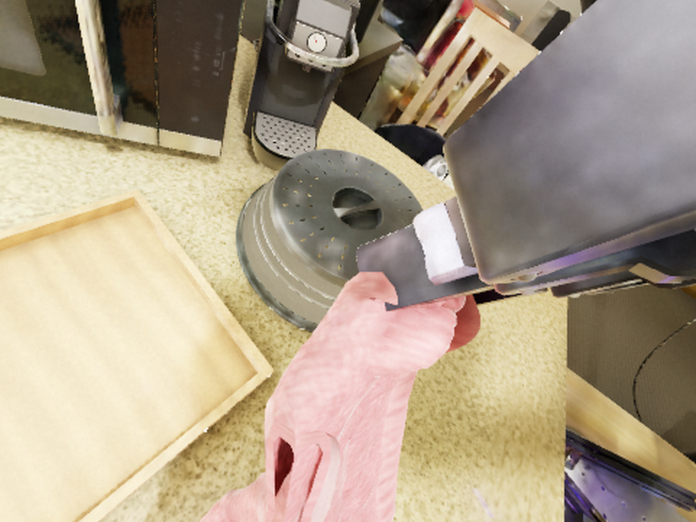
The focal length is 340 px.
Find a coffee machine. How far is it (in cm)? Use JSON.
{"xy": [290, 46], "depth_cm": 36.9}
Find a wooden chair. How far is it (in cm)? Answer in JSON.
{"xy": [510, 45], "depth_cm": 89.4}
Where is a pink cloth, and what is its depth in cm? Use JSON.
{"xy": [307, 427], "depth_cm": 8.1}
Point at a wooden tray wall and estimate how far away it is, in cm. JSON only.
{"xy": [253, 354], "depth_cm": 32.5}
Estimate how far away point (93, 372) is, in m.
0.284
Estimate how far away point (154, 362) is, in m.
0.305
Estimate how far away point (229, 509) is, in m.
0.152
